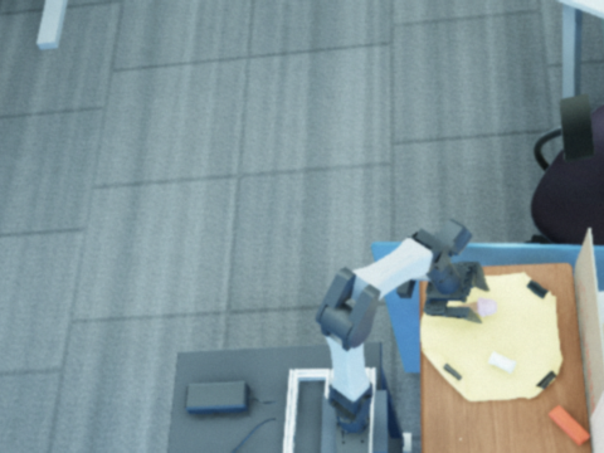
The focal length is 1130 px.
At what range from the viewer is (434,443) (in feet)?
7.65

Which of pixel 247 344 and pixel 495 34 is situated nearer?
pixel 247 344

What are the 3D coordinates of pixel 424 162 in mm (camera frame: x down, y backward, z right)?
(-200, -3564, 386)

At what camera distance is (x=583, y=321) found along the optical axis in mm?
2387

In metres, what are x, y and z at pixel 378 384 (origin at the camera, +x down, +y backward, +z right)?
(0.348, -2.497, 0.168)

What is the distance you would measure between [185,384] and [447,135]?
140.8cm

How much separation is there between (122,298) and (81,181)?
19.71 inches

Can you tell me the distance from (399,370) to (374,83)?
1.05 m

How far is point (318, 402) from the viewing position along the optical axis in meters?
2.50

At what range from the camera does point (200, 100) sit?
3.88 m

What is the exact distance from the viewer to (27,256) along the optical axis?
366.8 centimetres

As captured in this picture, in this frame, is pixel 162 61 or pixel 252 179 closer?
pixel 252 179

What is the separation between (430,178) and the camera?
3529mm

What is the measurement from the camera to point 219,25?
4.05m

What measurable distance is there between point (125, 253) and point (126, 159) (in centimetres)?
37.4

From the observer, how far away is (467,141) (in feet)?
11.73
